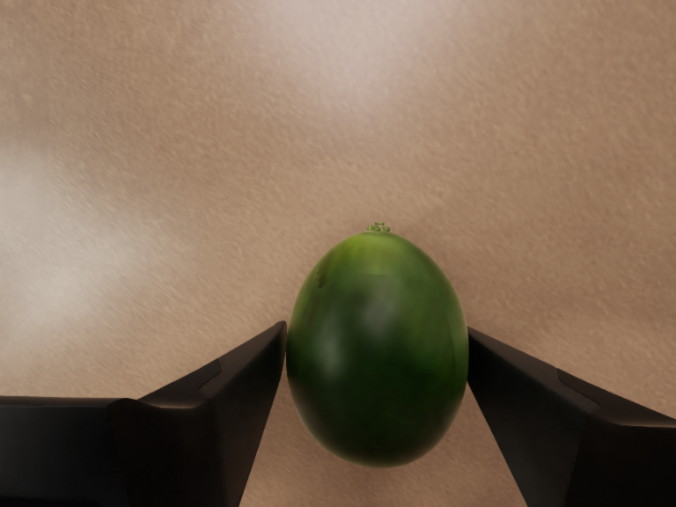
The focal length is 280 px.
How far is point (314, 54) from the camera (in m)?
0.10
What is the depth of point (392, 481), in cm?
15.1
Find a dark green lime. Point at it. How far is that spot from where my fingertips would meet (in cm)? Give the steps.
Where the fingertips would meet: pixel (371, 337), depth ~ 10.5 cm
Dark green lime: pixel (402, 400), depth ~ 6.8 cm
Forward = object depth - fingertip depth = 6.8 - 10.5 = -3.7 cm
Right of the fingertips ~ 0.3 cm
Down from the fingertips ~ 0.4 cm
Distance = sqrt(forward**2 + right**2 + down**2) = sqrt((-3.7)**2 + 0.3**2 + 0.4**2) = 3.7 cm
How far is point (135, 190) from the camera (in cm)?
12.0
